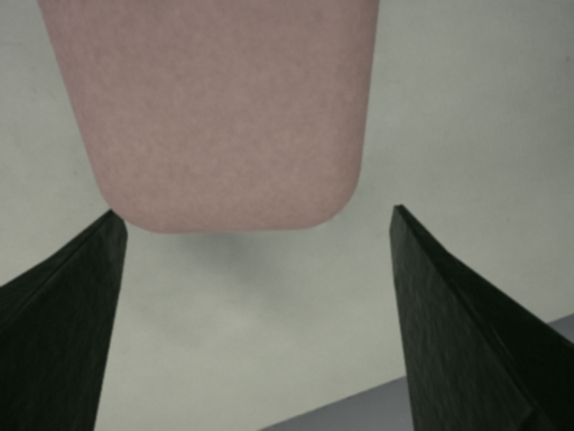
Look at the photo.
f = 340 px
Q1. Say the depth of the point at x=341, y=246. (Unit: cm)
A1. ~28.7 centimeters

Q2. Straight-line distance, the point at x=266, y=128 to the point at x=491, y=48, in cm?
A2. ~21.9 centimeters

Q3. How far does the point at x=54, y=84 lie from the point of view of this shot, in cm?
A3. ~21.2 centimeters

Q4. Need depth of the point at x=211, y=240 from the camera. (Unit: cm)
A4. ~27.7 centimeters

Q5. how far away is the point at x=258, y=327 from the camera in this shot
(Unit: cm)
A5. ~33.0 centimeters

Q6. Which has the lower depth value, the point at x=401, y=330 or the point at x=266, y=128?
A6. the point at x=266, y=128

